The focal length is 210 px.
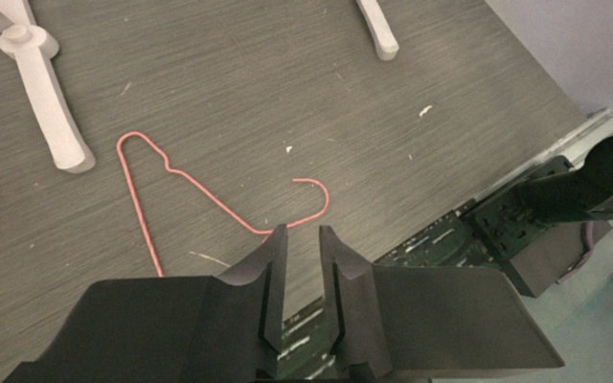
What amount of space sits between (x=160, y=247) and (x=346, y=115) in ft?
1.01

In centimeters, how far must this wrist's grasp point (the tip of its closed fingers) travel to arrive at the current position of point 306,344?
18.7

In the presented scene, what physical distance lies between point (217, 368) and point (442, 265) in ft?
1.07

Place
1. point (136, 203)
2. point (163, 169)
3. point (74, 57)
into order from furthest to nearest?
point (74, 57)
point (163, 169)
point (136, 203)

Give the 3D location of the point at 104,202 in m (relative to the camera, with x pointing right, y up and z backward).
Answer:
(-0.245, -0.013, -0.259)

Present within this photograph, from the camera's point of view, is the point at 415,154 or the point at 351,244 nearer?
the point at 351,244

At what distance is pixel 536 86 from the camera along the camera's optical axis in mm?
391

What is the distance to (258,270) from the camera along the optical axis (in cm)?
7.4

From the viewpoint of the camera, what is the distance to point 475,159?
1.105 ft

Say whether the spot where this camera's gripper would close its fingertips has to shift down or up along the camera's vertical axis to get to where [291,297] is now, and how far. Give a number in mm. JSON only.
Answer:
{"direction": "down", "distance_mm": 108}

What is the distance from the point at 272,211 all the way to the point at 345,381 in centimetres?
22.7

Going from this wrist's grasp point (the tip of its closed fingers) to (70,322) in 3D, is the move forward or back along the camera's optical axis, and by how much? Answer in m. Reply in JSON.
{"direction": "back", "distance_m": 0.112}

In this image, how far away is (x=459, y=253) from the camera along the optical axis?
0.29m

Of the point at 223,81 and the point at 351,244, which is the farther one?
the point at 223,81

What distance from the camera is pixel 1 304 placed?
0.734 ft

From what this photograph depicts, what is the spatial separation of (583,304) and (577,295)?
14 millimetres

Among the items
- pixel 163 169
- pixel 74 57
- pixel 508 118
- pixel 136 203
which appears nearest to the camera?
pixel 136 203

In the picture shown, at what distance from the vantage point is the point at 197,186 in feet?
0.89

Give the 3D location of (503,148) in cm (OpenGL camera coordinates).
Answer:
(32.1, 7.0, -34.8)

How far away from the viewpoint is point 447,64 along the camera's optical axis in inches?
14.89

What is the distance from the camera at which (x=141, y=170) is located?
273 millimetres

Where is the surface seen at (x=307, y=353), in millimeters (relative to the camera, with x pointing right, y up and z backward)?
(2, -185, -243)

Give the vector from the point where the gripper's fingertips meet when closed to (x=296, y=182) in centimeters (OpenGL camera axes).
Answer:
(-1.2, 3.2, -15.0)

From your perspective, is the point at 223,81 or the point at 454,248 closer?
the point at 454,248

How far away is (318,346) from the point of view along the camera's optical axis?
9.70 inches

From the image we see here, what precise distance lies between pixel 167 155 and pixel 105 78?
14.6 centimetres

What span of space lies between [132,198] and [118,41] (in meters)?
0.24
